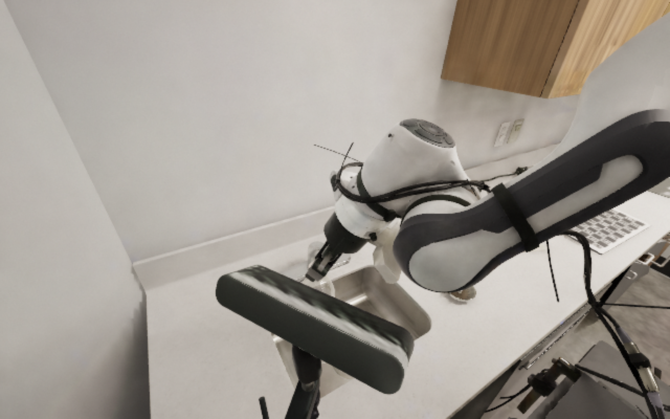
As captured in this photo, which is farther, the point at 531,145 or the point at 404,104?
the point at 531,145

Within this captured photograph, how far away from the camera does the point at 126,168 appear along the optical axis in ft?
2.03

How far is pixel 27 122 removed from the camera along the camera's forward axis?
1.580ft

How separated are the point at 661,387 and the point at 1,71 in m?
1.41

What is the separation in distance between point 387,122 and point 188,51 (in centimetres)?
59.7

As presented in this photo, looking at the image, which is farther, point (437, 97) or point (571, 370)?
point (437, 97)

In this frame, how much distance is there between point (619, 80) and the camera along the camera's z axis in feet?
0.76

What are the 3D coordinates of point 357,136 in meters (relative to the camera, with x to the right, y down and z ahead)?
(0.072, -0.234, 0.899)

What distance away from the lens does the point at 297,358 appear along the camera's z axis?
0.25m

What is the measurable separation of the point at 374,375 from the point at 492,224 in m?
0.17

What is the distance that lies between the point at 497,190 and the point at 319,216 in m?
0.73

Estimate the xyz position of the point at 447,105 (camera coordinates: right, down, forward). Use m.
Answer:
(0.418, -0.387, 1.040)

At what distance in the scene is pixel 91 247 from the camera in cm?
62.1

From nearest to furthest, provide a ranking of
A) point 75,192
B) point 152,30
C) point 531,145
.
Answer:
point 152,30 → point 75,192 → point 531,145

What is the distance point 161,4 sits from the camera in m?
0.52

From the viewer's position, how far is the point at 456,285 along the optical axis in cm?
29.3

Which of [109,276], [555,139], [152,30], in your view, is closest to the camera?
[152,30]

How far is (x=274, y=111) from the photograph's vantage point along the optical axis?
2.379 feet

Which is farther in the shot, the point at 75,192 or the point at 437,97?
the point at 437,97

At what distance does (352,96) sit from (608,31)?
2.149ft

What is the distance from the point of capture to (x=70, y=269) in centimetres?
58.7

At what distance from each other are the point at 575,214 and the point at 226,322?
0.72 meters

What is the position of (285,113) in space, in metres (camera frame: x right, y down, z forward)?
(-0.132, -0.254, 0.742)
